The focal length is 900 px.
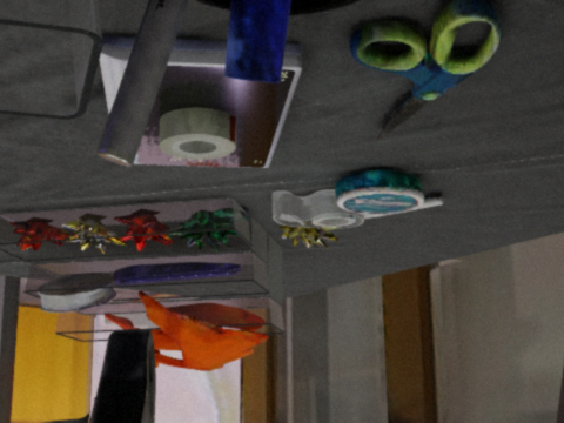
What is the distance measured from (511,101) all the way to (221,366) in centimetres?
53.1

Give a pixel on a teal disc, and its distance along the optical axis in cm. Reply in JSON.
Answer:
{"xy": [404, 195], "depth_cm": 78.7}

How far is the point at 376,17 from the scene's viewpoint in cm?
51.4

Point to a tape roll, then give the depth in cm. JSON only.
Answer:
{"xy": [182, 133], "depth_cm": 59.3}

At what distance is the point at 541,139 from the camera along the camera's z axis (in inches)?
28.13

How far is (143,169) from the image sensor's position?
0.780 metres

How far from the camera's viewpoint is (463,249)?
1088 millimetres

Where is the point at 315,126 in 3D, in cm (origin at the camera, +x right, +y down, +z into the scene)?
(2.5, -6.4, 68.3)

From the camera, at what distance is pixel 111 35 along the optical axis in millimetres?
533

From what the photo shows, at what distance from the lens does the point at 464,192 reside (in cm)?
85.3

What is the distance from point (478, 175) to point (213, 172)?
0.770 ft

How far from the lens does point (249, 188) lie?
83.7 centimetres

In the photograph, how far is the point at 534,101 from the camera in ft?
2.094

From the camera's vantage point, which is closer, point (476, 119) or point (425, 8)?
point (425, 8)

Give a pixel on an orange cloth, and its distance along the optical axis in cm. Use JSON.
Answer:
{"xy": [212, 355], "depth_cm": 100.0}

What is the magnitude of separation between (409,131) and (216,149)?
6.26 inches

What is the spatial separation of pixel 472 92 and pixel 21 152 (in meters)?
0.363

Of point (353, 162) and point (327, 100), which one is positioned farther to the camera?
point (353, 162)

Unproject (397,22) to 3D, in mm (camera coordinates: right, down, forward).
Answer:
(66, -107, 515)

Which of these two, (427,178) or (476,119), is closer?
(476,119)
